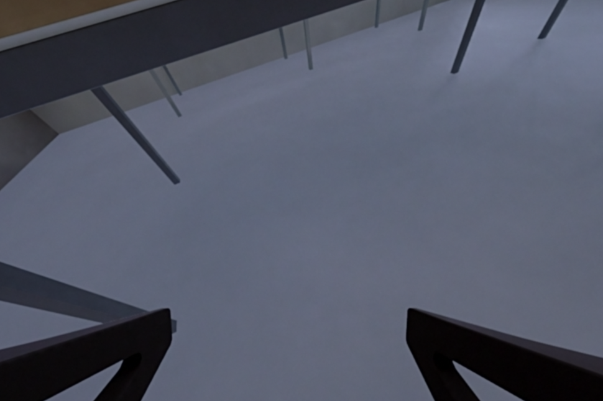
[request] How far apart are the fingertips and pixel <20, 99>?
[reply] It's 35.3 centimetres.
[request] From the wrist camera, does pixel <4, 75> show up left or right of the gripper?
[reply] Should be left.
[request] How far does the TCP still need to travel forward to reach the level of pixel <4, 75>?
[reply] 13.3 centimetres.
[request] Is pixel <4, 75> higher or lower than the gripper's aim point in the wrist camera, and by what distance?
[reply] A correction of 16.4 centimetres up.
